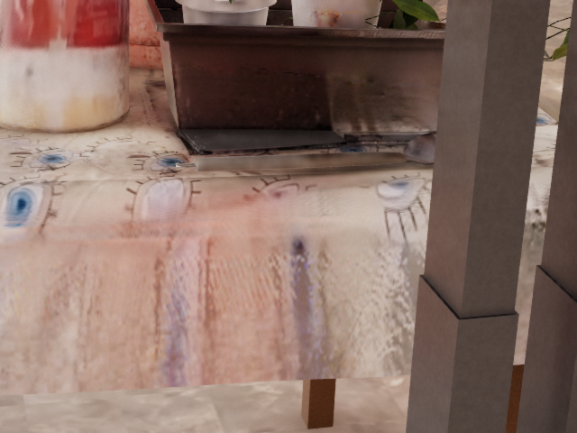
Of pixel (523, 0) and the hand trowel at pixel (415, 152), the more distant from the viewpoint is the hand trowel at pixel (415, 152).
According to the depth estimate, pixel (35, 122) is 1.51 m from the camera.
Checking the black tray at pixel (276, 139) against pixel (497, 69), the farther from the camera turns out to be the black tray at pixel (276, 139).
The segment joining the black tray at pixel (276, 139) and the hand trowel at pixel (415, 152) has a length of 0.15 m.
